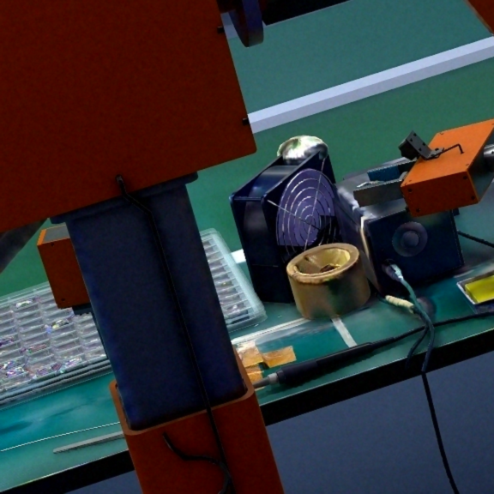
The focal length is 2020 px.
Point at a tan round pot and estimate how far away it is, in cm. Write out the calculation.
Position in the image: (331, 294)
Opposite edges: (292, 290), (365, 271)
Size in pixels = √((365 − 292)² + (290 − 271)²) = 75 px
Actual size ≈ 9.4 cm
Depth = focal length × actual size ÷ size in pixels = 2020 × 9.4 ÷ 75 = 253.2 cm
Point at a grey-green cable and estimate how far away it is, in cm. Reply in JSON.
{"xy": [400, 280], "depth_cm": 246.9}
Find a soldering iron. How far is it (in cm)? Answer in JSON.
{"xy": [346, 354], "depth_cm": 238.2}
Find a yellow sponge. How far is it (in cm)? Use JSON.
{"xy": [481, 292], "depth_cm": 244.1}
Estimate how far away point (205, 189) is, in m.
3.042
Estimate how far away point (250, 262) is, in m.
2.573
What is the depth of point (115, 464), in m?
2.331
